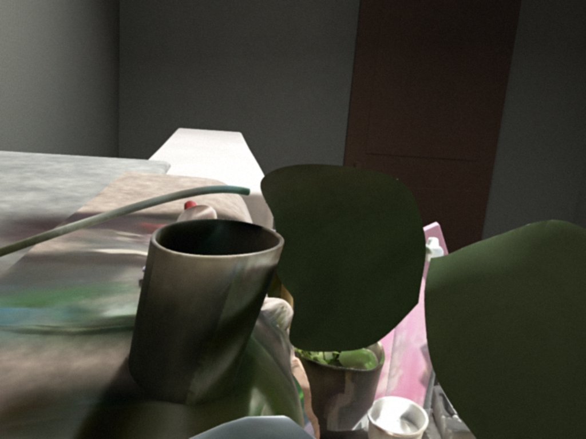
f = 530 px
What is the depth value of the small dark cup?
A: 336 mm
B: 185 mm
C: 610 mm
B

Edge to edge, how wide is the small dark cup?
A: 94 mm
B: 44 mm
B

